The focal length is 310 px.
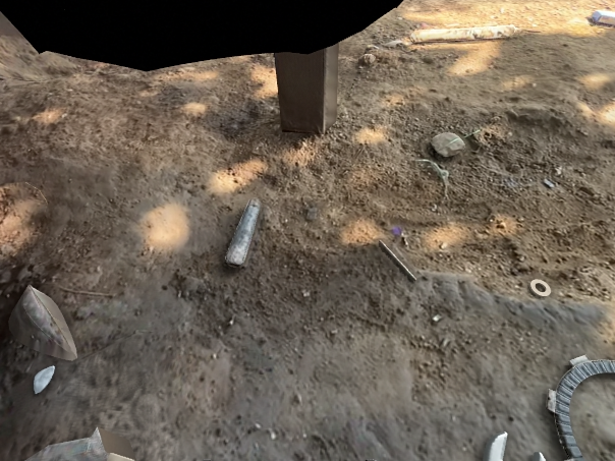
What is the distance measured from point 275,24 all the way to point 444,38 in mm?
691

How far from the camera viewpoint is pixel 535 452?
231 millimetres

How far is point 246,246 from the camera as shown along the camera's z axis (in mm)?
315

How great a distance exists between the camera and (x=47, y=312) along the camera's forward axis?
26.8 cm

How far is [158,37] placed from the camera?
0.051 ft

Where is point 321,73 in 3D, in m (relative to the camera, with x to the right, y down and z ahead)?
(0.015, -0.186, 0.370)

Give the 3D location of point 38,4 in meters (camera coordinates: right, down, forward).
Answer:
(-0.011, -0.009, 0.013)

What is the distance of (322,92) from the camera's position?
385 mm

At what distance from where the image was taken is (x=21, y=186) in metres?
0.347

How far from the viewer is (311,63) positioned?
36.3 cm

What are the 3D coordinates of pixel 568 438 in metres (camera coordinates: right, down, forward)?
(0.191, 0.153, 0.231)

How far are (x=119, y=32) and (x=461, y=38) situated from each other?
711 millimetres

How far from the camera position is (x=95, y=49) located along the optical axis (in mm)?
14

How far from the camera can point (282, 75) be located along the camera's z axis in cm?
37.4

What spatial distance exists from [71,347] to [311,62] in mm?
378
